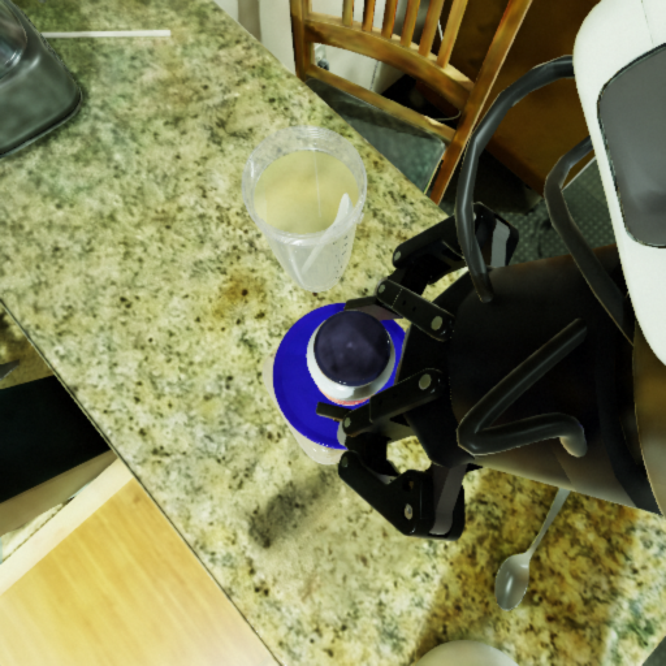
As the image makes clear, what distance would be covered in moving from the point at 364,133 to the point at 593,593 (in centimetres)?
91.0

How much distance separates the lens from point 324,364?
0.204 meters

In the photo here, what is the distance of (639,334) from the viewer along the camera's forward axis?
78 millimetres

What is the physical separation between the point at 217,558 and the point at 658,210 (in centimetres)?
49.2

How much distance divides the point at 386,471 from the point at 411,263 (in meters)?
0.107

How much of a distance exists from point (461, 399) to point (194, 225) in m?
0.485

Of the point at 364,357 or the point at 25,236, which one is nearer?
the point at 364,357

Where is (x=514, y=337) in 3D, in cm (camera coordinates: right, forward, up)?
(4.9, 10.9, -0.1)

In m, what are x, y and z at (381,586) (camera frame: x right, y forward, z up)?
(0.052, 0.432, -0.271)

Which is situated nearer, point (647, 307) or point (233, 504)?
point (647, 307)

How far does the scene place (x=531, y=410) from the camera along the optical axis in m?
0.104

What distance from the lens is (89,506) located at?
1.764ft

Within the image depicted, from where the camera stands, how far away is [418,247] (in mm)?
201

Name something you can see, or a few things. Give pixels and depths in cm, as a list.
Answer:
- chair (358, 104): 95.5 cm
- clear plastic cup (316, 178): 40.2 cm
- thin white stick (107, 34): 58.8 cm

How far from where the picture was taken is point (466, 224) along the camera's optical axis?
0.120 meters

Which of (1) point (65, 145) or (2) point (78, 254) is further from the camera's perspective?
(1) point (65, 145)

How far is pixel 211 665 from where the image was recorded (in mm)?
496

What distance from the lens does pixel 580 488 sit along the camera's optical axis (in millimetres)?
107
